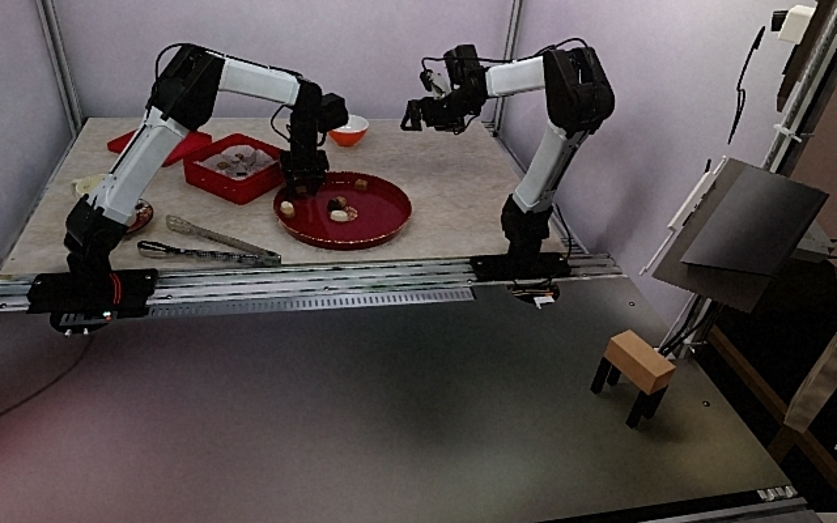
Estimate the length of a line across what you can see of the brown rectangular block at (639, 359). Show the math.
True span ≈ 5.8 cm
Edge pixels: (626, 376), (651, 346)
Apparent span = √((651 - 626)² + (376 - 346)²) = 39 px
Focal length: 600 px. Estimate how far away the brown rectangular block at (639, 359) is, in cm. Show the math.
Distance = focal length × true span / apparent span = 600 × 5.8 / 39 = 89.2 cm
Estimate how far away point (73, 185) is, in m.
1.198
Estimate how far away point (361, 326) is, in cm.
104.0
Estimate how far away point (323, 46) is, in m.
1.674
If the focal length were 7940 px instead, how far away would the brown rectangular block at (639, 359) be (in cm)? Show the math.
Distance = focal length × true span / apparent span = 7940 × 5.8 / 39 = 1180.8 cm
